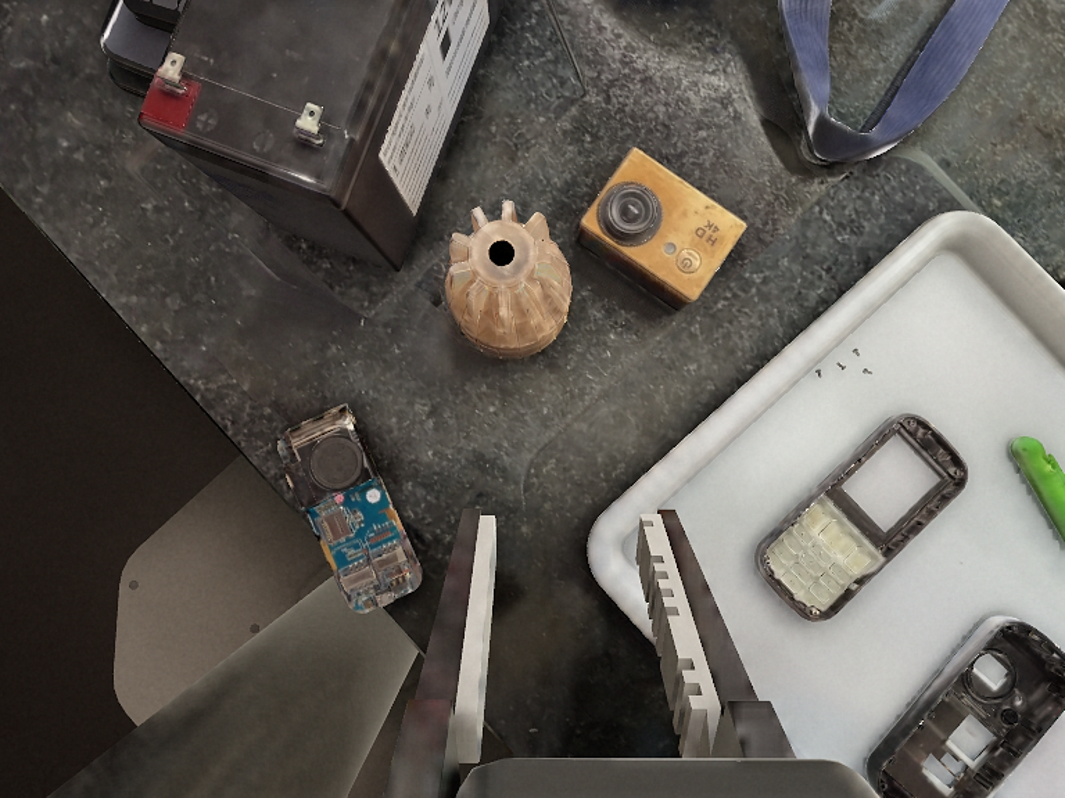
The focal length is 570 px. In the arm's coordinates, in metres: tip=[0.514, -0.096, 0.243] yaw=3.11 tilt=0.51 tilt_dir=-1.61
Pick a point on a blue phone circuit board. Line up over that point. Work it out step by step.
Blue phone circuit board: pixel (384, 557)
Going straight down, the gripper lands at: (547, 472)
Gap right in the picture ≈ -0.074 m
Gap up in the picture ≈ -0.038 m
Picture right, in the arm's axes = (cos(yaw), sin(yaw)) = (cos(3.11), sin(3.11)) = (-1.000, 0.032)
Picture up, in the arm's axes = (-sin(yaw), cos(yaw)) = (-0.032, -1.000)
Move = gap right × picture right + gap up × picture up = -0.074 × (-1.000, 0.032) + (-0.038) × (-0.032, -1.000) = (0.075, 0.036) m
Target = tip + move = (0.514, -0.096) + (0.075, 0.036) = (0.589, -0.060) m
Distance to move = √(0.075² + 0.036²) = 0.083 m
Lined up before moving (within 0.02 m)? 0.083 ≥ 0.02, so no
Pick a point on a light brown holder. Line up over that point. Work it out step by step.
Light brown holder: pixel (492, 298)
Going straight down, the gripper lands at: (547, 472)
Gap right in the picture ≈ -0.021 m
Gap up in the picture ≈ 0.067 m
Picture right, in the arm's axes = (cos(yaw), sin(yaw)) = (cos(3.11), sin(3.11)) = (-1.000, 0.032)
Picture up, in the arm's axes = (-sin(yaw), cos(yaw)) = (-0.032, -1.000)
Move = gap right × picture right + gap up × picture up = -0.021 × (-1.000, 0.032) + 0.067 × (-0.032, -1.000) = (0.019, -0.068) m
Target = tip + move = (0.514, -0.096) + (0.019, -0.068) = (0.533, -0.164) m
Distance to move = √(0.019² + (-0.068)²) = 0.071 m
Lined up before moving (within 0.02 m)? 0.071 ≥ 0.02, so no
